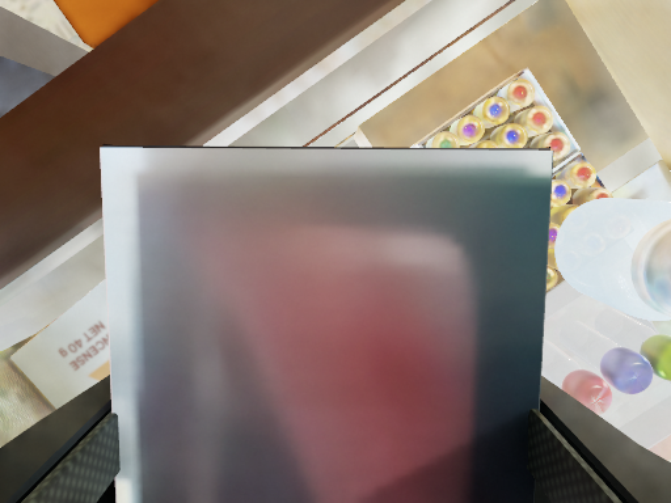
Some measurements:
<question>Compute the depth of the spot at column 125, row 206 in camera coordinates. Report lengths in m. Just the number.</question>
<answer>0.078</answer>
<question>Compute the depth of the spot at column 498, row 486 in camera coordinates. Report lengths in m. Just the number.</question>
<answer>0.083</answer>
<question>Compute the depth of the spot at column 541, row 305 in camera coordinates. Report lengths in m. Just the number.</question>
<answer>0.080</answer>
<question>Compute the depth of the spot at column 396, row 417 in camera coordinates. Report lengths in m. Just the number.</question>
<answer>0.082</answer>
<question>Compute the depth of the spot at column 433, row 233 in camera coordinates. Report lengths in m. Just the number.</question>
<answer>0.079</answer>
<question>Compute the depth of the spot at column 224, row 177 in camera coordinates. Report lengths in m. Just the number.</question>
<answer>0.078</answer>
